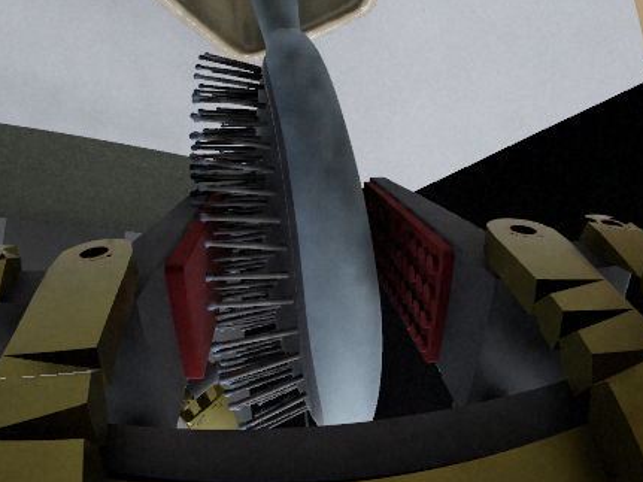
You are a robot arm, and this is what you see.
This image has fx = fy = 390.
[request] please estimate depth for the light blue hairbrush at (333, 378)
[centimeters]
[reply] The light blue hairbrush at (333, 378) sits about 6.8 centimeters away.
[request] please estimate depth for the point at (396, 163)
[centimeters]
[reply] The point at (396, 163) sits about 54.8 centimeters away.
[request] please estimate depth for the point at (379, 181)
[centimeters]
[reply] The point at (379, 181) sits about 10.4 centimeters away.
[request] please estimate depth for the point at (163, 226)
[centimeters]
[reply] The point at (163, 226) sits about 6.8 centimeters away.
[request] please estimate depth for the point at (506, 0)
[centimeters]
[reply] The point at (506, 0) sits about 25.9 centimeters away.
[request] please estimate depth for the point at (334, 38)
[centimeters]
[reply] The point at (334, 38) sits about 29.7 centimeters away.
